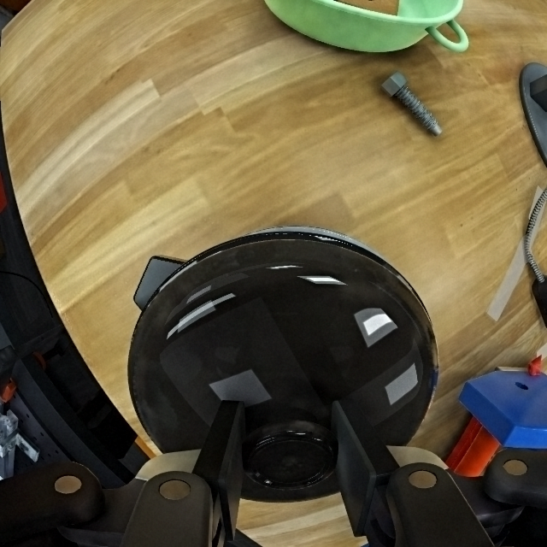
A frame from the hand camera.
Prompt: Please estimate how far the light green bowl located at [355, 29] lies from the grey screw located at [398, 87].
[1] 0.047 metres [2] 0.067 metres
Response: 1

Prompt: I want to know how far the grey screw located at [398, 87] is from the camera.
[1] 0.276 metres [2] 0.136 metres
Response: 2

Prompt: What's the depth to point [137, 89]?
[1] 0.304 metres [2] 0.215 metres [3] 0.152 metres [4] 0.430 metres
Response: 3

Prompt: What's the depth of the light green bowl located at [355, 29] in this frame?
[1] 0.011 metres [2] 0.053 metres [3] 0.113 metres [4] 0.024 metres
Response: 3

